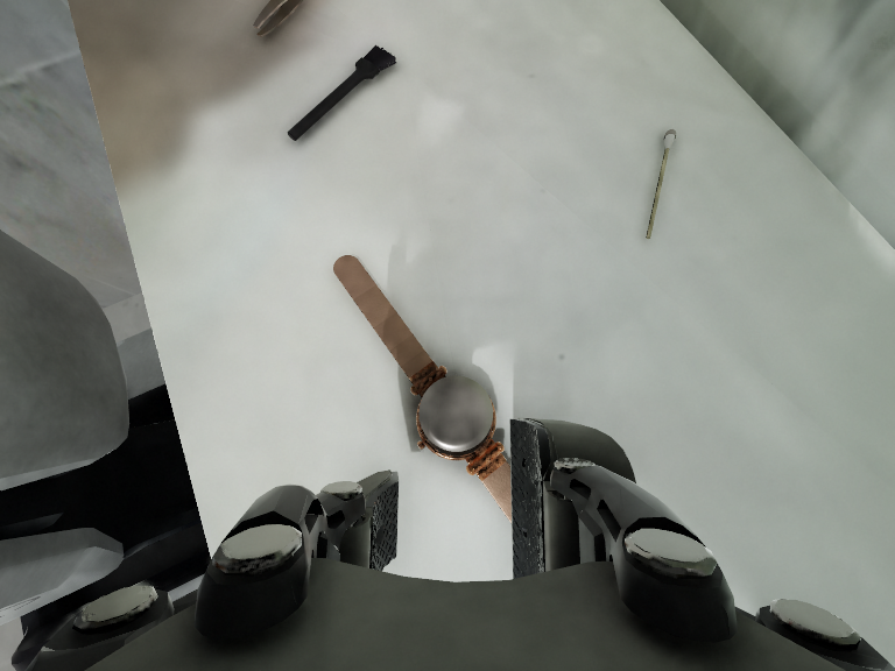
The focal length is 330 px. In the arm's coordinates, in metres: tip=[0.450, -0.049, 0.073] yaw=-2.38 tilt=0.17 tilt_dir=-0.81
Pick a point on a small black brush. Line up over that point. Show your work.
Small black brush: at (375, 65)
Where the gripper would land: (452, 483)
Offset right in the picture ≈ -0.043 m
Offset up in the picture ≈ 0.220 m
Picture right, in the arm's axes = (cos(yaw), sin(yaw)) = (cos(-2.38), sin(-2.38)) = (-0.724, -0.690)
Picture up, in the arm's axes = (-sin(yaw), cos(yaw)) = (0.690, -0.724)
Move = offset right × picture right + offset up × picture up = -0.043 × (-0.724, -0.690) + 0.220 × (0.690, -0.724) = (0.183, -0.130) m
Goal = tip + move = (0.450, -0.049) + (0.183, -0.130) = (0.633, -0.179) m
Distance to move = √(0.183² + (-0.130)²) = 0.224 m
Lined up already (within 0.02 m)? 0.224 ≥ 0.02, so no
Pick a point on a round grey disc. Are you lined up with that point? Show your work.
Round grey disc: at (466, 405)
Where the gripper would land: (452, 483)
Offset right in the picture ≈ 0.006 m
Offset up in the picture ≈ 0.031 m
Picture right, in the arm's axes = (cos(yaw), sin(yaw)) = (cos(-2.38), sin(-2.38)) = (-0.724, -0.690)
Picture up, in the arm's axes = (-sin(yaw), cos(yaw)) = (0.690, -0.724)
Move = offset right × picture right + offset up × picture up = 0.006 × (-0.724, -0.690) + 0.031 × (0.690, -0.724) = (0.017, -0.027) m
Goal = tip + move = (0.450, -0.049) + (0.017, -0.027) = (0.467, -0.076) m
Distance to move = √(0.017² + (-0.027)²) = 0.032 m
Lined up (within 0.02 m)? 0.032 ≥ 0.02, so no
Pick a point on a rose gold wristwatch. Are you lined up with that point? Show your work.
Rose gold wristwatch: at (394, 331)
Where the gripper would land: (452, 483)
Offset right in the picture ≈ -0.026 m
Offset up in the picture ≈ 0.064 m
Picture right, in the arm's axes = (cos(yaw), sin(yaw)) = (cos(-2.38), sin(-2.38)) = (-0.724, -0.690)
Picture up, in the arm's axes = (-sin(yaw), cos(yaw)) = (0.690, -0.724)
Move = offset right × picture right + offset up × picture up = -0.026 × (-0.724, -0.690) + 0.064 × (0.690, -0.724) = (0.063, -0.028) m
Goal = tip + move = (0.450, -0.049) + (0.063, -0.028) = (0.513, -0.077) m
Distance to move = √(0.063² + (-0.028)²) = 0.069 m
Lined up (within 0.02 m)? 0.069 ≥ 0.02, so no
